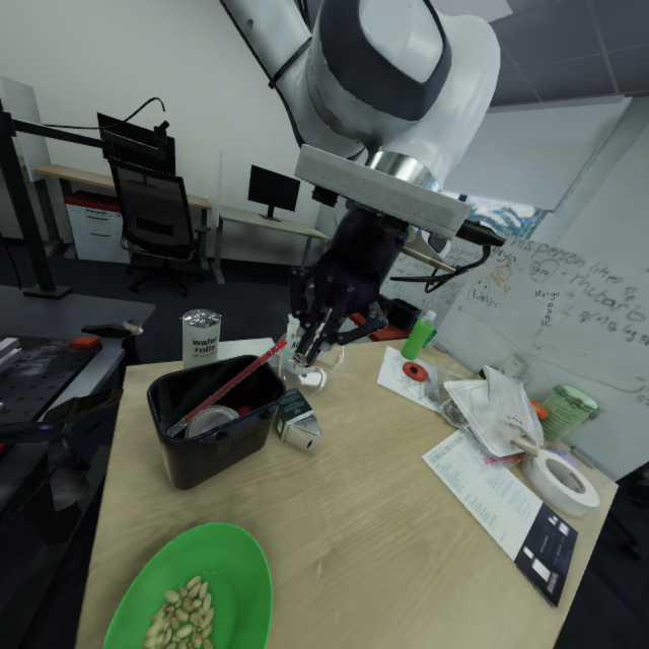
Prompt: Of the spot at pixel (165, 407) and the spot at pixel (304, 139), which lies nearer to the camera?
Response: The spot at pixel (304, 139).

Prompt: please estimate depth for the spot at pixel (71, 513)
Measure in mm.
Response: About 732mm.

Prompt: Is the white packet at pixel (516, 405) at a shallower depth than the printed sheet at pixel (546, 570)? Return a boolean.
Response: False

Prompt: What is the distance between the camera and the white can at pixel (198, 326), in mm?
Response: About 445mm.

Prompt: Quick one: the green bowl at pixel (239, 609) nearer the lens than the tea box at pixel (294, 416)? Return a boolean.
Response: True

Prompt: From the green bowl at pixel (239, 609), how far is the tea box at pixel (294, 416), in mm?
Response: About 262mm.

